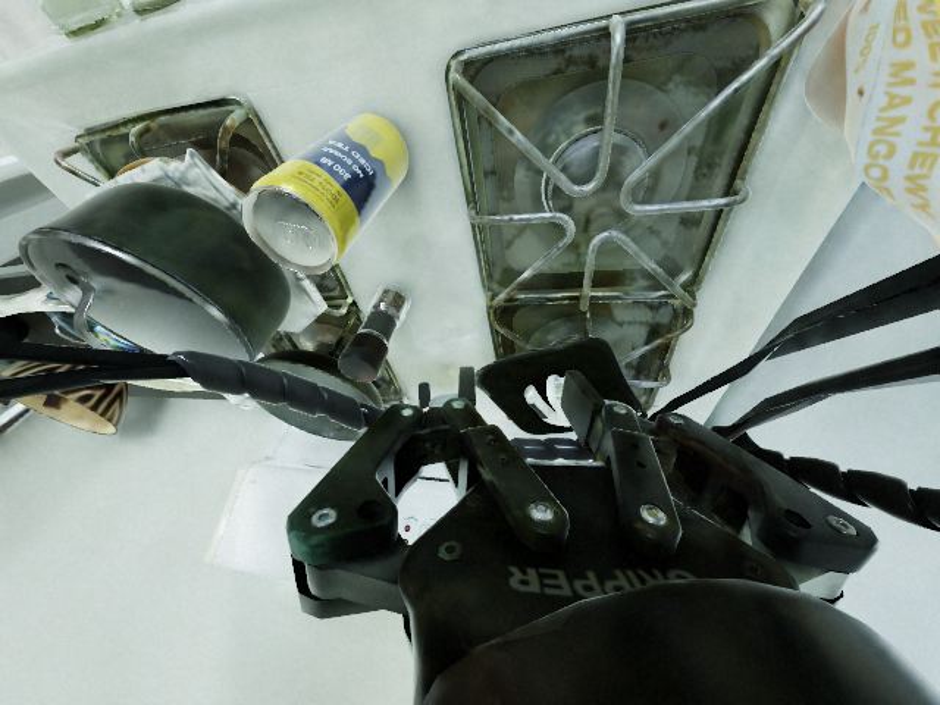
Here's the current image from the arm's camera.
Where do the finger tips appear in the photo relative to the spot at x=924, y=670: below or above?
above
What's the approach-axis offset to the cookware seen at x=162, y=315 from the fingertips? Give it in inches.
around 4.1 in
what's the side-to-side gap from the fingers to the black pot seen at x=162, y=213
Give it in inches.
left: 9.8 in
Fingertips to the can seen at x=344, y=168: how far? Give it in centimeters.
around 16.6 cm
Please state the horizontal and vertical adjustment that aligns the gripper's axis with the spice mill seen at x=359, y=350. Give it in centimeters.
left: 12.6 cm, then down: 3.4 cm
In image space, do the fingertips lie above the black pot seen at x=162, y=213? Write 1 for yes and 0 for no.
0
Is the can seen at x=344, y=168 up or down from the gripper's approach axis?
up
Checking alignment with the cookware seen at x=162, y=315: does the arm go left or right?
left
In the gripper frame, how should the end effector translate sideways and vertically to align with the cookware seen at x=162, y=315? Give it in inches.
left: 10.3 in, then up: 0.5 in
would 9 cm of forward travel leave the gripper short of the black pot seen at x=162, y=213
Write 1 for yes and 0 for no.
1
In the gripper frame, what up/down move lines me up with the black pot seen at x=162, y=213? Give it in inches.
up: 3.4 in
